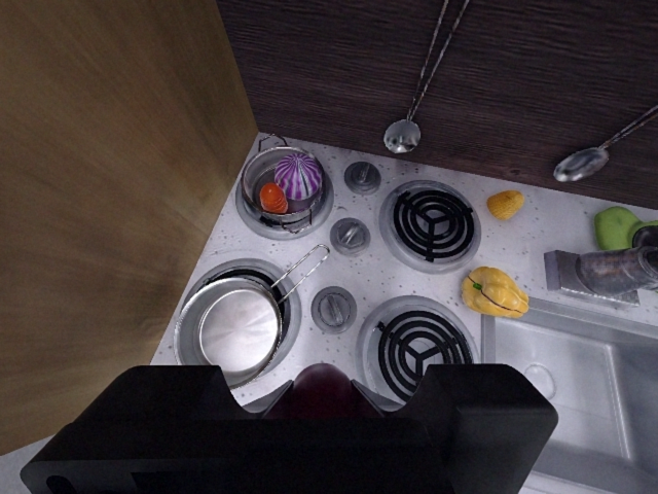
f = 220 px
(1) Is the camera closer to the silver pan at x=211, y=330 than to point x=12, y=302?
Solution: no
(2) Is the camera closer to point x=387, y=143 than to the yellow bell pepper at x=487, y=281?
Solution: no
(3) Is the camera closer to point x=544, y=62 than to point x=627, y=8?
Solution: no
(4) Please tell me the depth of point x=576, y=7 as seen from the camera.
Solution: 16 cm
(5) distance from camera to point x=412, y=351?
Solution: 24 cm
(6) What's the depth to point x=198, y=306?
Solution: 22 cm
